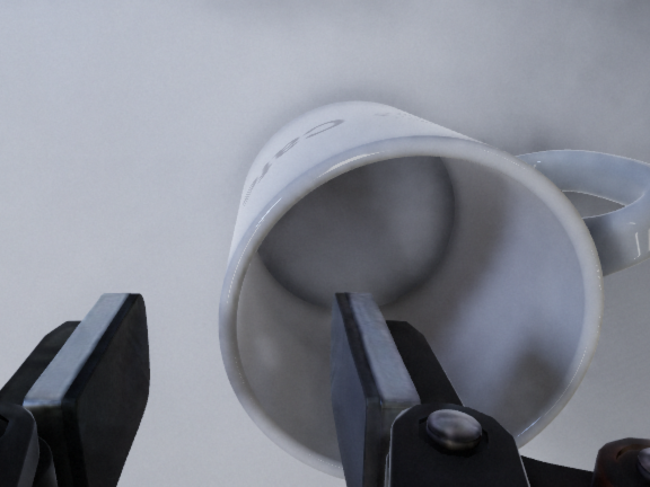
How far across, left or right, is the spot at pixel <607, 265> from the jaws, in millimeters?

right: 81

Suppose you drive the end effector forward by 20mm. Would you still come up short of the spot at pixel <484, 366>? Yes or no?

yes

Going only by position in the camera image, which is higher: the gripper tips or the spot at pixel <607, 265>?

the spot at pixel <607, 265>

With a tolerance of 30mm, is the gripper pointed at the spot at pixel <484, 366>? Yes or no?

no

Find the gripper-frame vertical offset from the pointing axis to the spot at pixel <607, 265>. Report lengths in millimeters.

up: 6

